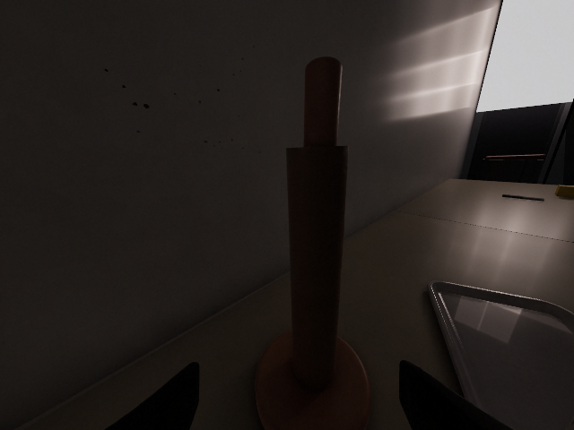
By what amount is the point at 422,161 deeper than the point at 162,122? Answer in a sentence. Measured from the camera, the point at 422,161 sits behind the point at 162,122 by 80.3 cm.
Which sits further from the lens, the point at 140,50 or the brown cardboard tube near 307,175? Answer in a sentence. Of the brown cardboard tube near 307,175 and the point at 140,50, the camera is farther from the point at 140,50.
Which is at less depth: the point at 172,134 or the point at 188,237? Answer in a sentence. Of the point at 172,134 and the point at 188,237, the camera is closer to the point at 172,134.
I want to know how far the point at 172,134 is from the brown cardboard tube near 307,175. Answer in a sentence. The distance from the point at 172,134 to the brown cardboard tube near 307,175 is 19.9 cm.
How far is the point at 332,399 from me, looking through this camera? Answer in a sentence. The camera is separated from the point at 332,399 by 20.3 cm.
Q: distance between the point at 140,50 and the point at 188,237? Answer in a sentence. From the point at 140,50 to the point at 188,237 it is 22.0 cm.
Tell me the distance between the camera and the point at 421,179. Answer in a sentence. The camera is separated from the point at 421,179 by 108.5 cm.
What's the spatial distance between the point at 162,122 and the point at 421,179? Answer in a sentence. The actual distance between the point at 162,122 and the point at 421,179 is close to 122.2 cm.
